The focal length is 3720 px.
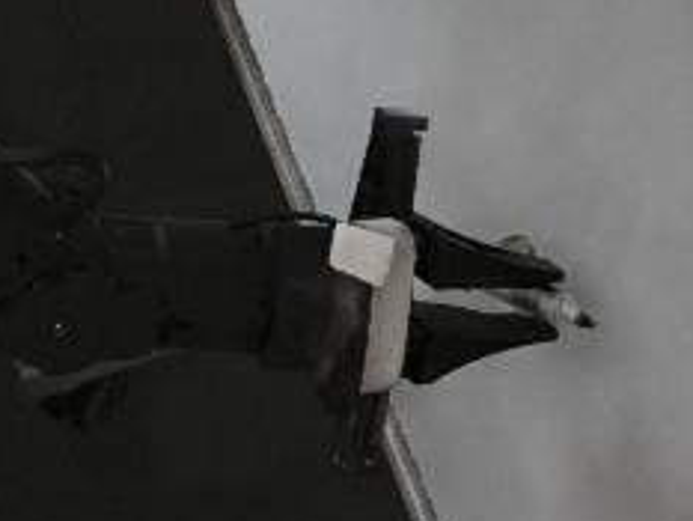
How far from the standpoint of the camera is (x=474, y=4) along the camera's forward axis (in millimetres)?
1780

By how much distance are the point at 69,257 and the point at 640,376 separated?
0.950ft

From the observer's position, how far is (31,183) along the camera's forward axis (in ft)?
5.02

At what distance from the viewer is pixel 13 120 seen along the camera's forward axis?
2.70m

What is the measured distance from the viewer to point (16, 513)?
8.384 ft

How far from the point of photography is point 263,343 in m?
1.59

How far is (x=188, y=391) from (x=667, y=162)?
0.98 meters

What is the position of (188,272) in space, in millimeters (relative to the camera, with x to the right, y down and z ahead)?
(-66, 5, 1562)

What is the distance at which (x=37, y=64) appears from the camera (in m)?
2.72

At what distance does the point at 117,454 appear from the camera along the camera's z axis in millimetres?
2574

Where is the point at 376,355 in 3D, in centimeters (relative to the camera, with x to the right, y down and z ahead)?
(1.2, 3.9, 153.2)

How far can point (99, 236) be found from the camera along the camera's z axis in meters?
1.57
